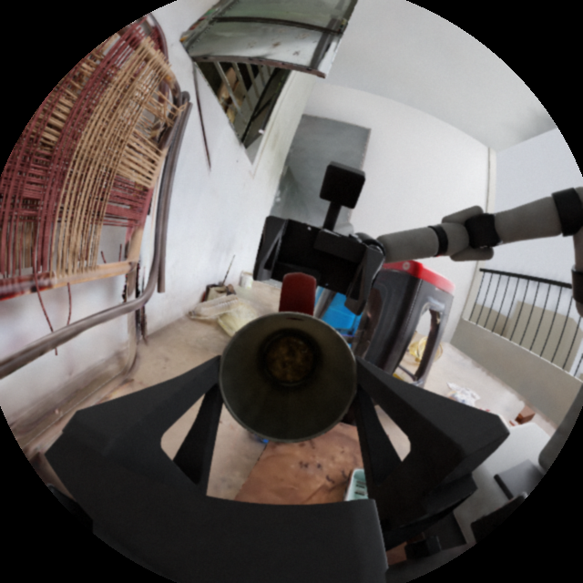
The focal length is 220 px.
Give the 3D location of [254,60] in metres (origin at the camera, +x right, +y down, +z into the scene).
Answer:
(-0.097, -0.607, 0.326)

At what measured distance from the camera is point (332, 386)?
112 millimetres

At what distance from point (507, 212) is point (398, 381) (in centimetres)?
46.9

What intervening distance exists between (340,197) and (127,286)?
47.6cm

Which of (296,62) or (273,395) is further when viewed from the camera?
(296,62)

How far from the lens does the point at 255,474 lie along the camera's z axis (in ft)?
0.808

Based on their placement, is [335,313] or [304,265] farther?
[335,313]

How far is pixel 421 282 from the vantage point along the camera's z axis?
420 mm

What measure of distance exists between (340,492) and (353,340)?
0.652 m

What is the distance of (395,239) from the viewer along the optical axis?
338 millimetres

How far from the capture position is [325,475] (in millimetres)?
272

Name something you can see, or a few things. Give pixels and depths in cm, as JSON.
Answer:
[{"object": "woven folding chair", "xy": [92, 149], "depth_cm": 16.8}, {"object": "cup", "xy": [287, 353], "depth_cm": 14.5}]

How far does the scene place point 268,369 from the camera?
144 millimetres

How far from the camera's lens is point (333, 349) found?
0.112 meters

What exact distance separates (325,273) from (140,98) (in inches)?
16.99

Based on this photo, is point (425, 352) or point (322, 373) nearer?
point (322, 373)

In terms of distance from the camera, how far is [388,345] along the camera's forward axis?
1.412 feet

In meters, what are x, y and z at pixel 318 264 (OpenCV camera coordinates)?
(0.031, -0.031, 0.245)
